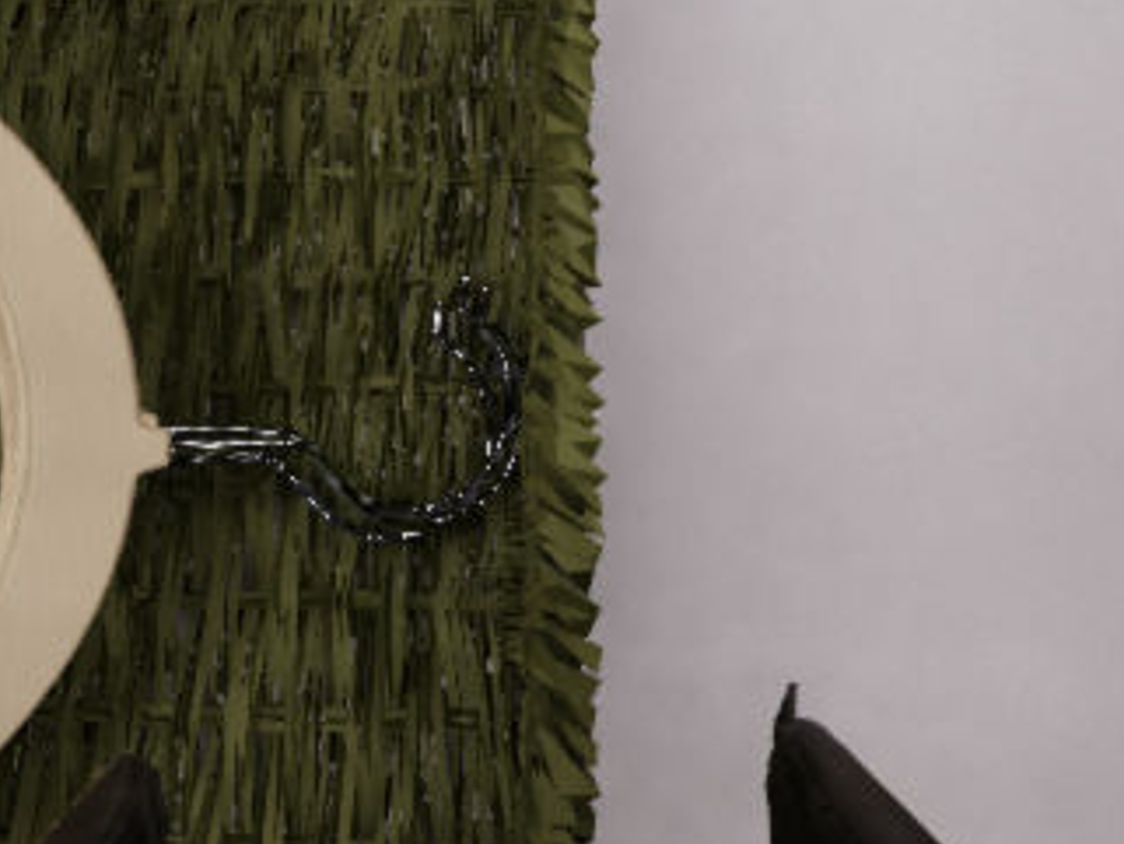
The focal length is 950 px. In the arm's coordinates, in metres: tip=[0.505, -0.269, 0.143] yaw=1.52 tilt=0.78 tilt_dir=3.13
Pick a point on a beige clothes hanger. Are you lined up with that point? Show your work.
Beige clothes hanger: pixel (92, 418)
Going straight down, the gripper lands at: (491, 689)
Error right in the image ≈ -0.069 m
Error up in the image ≈ 0.051 m
Image right, in the arm's axes = (cos(yaw), sin(yaw)) = (cos(1.52), sin(1.52)) = (0.051, 0.999)
Image up, in the arm's axes = (-sin(yaw), cos(yaw)) = (-0.999, 0.051)
Move = error right × image right + error up × image up = -0.069 × (0.051, 0.999) + 0.051 × (-0.999, 0.051) = (-0.054, -0.066) m
New position = tip + move = (0.505, -0.269) + (-0.054, -0.066) = (0.451, -0.335) m
Distance to move = √((-0.054)² + (-0.066)²) = 0.085 m
Lined up (within 0.02 m)? 0.085 ≥ 0.02, so no
